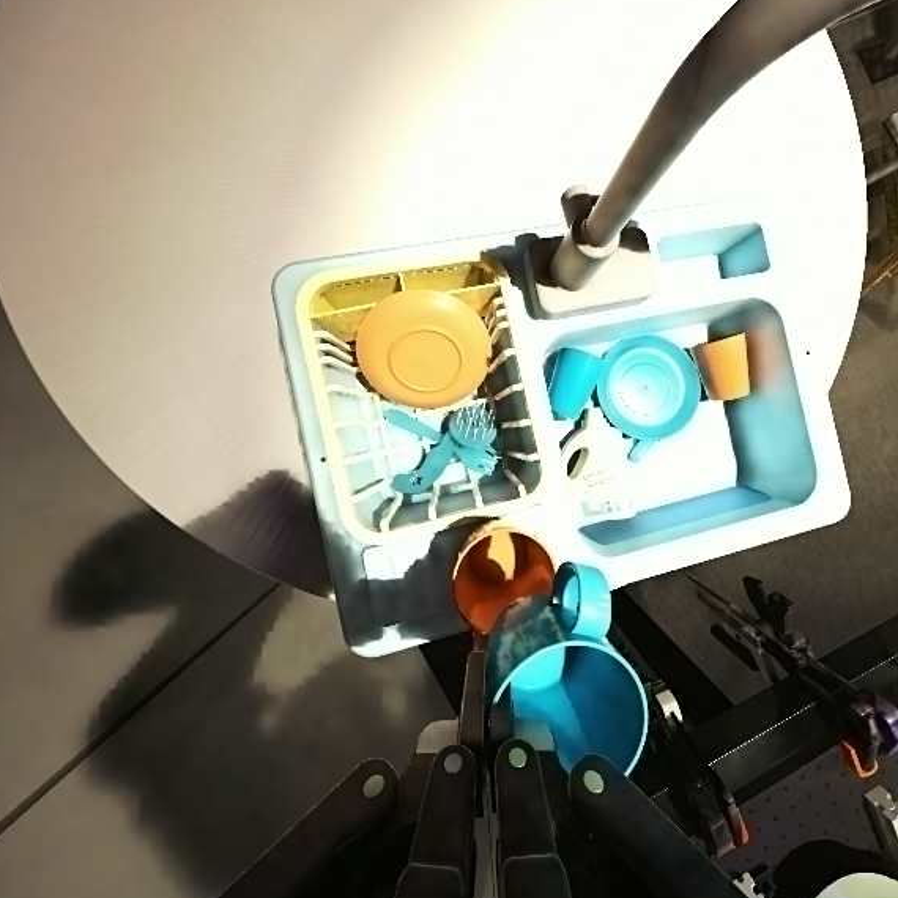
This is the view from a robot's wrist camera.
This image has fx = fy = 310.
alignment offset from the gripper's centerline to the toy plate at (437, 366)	Left: 4.2 cm and up: 14.4 cm.
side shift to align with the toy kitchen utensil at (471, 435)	Left: 1.7 cm.
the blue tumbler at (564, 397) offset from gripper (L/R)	Right: 5.8 cm.
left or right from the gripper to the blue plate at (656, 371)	Right.
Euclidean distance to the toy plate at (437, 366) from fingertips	18.1 cm.
